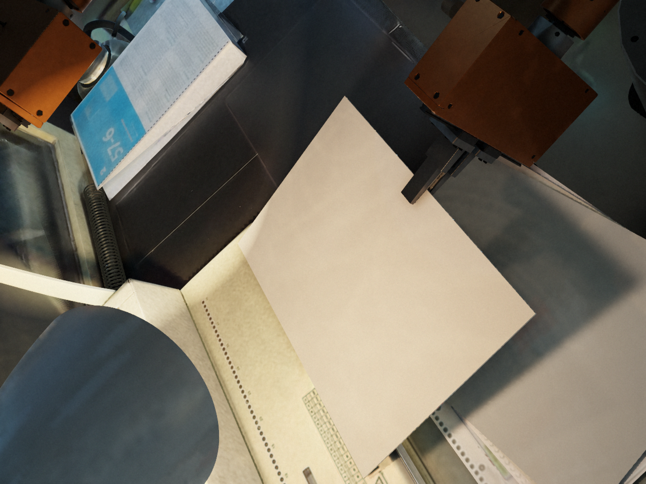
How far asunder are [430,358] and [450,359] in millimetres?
19

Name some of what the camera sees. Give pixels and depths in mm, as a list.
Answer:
- black spiral binding coils [87,205]: 943 mm

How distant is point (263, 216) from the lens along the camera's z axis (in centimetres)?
68.7

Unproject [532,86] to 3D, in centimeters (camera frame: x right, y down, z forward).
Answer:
(16.3, -12.0, 48.1)

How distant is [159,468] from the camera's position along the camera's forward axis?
29.6 centimetres

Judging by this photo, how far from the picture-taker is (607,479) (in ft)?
1.51

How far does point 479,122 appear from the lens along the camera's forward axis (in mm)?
482

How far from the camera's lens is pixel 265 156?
797mm

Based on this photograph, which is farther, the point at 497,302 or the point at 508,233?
the point at 508,233

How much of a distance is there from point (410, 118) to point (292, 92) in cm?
19.2

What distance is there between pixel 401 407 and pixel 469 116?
0.794 ft

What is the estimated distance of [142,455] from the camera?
28.9 centimetres

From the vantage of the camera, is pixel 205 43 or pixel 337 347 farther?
pixel 205 43

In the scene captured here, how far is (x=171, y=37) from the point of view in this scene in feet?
3.11

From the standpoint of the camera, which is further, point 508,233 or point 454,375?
point 508,233

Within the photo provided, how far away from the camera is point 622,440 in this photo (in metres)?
0.46

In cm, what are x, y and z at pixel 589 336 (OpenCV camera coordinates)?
(21.6, 7.6, 50.1)

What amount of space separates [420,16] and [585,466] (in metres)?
1.54
